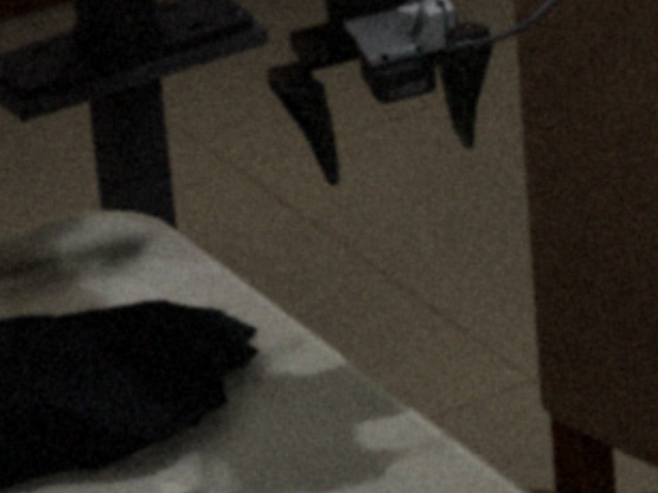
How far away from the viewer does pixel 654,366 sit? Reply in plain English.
Close to 386 cm.

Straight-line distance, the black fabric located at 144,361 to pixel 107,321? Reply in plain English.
Just about 6 cm.

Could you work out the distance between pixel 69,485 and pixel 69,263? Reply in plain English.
32 cm

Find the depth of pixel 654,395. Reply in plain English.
Somewhere near 388 cm.

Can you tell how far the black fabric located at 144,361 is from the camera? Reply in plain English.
I'd estimate 352 cm.

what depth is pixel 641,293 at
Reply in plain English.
About 384 cm from the camera.

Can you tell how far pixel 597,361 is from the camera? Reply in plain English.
Roughly 392 cm.

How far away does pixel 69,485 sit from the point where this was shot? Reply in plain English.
I'd say 346 cm.

